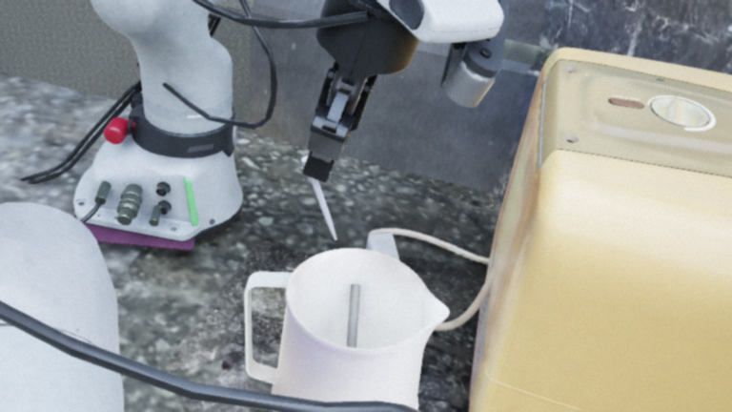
Operator: Compare the depth of the grey rod @ 354,292 and point 272,136; which is closer to the camera? Tell me briefly.
Robot: The grey rod @ 354,292 is closer.
Operator: Tell me how far into the scene the white cable @ 473,309 sits, measured from the camera. Tell me briefly.
Robot: About 35.3 inches.
Operator: Checking: how far is the thin white tapered rod @ 320,200 from my camera right now? Tell me briefly.
Robot: The camera is 26.7 inches from the thin white tapered rod @ 320,200.
Operator: Any idea how far the thin white tapered rod @ 320,200 is from the grey rod @ 354,292? Tell me briefly.
Robot: approx 5.4 inches
Operator: Which is the far one, point 544,289 or point 447,241? Tell me briefly.
Robot: I'd go with point 447,241.
Operator: Please give distance of the white cable @ 473,309 from point 272,136. Tell me briefly.
Robot: Around 20.4 inches.
